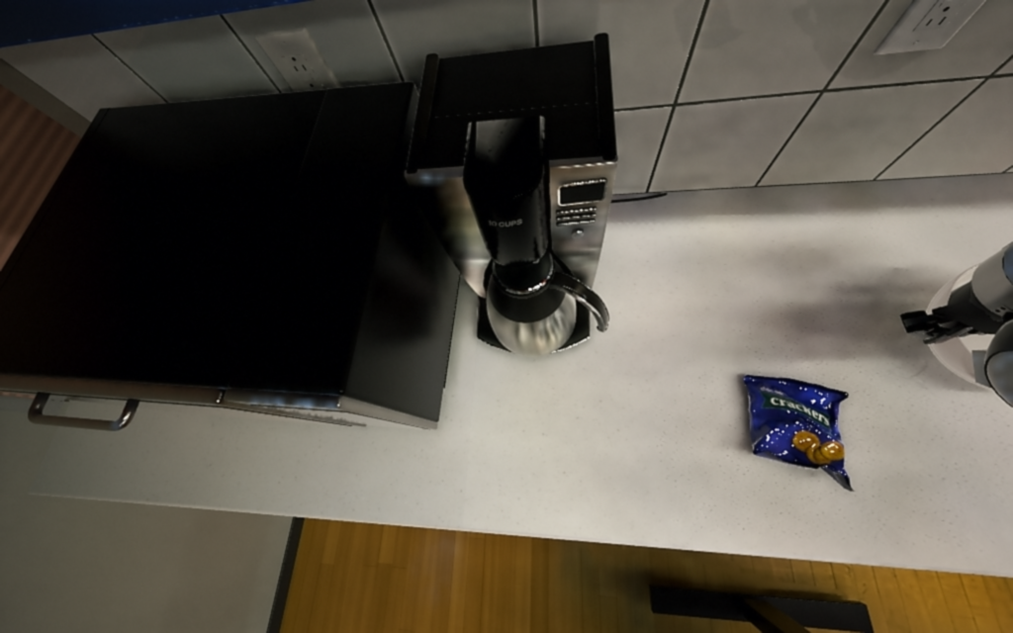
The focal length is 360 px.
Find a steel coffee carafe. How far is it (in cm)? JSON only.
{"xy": [551, 322], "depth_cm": 53.8}
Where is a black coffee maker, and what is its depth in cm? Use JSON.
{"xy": [493, 162], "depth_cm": 35.6}
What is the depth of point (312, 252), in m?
0.393
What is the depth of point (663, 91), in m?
0.534
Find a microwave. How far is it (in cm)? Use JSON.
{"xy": [232, 301], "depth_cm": 38.6}
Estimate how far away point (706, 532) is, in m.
0.522
